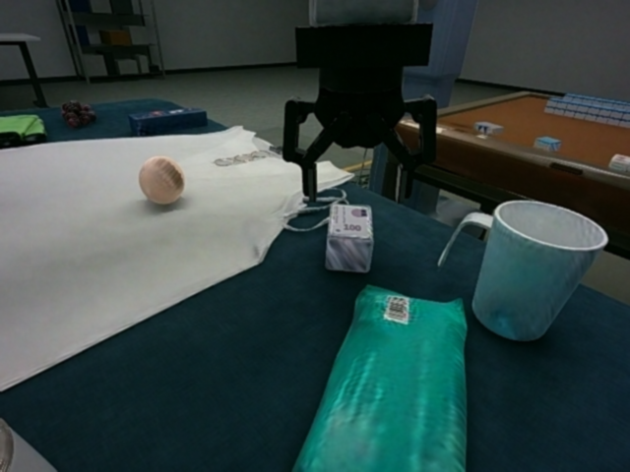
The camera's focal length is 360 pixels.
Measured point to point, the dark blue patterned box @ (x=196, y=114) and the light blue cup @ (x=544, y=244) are 0.765 m apart.
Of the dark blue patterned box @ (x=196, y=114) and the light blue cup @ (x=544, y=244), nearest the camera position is the light blue cup.
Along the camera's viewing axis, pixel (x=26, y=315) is 0.307 m out.
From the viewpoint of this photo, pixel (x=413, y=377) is 0.228 m away.
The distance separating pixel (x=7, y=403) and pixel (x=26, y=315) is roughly 0.090 m.
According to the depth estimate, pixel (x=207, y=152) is 0.679 m from the camera.
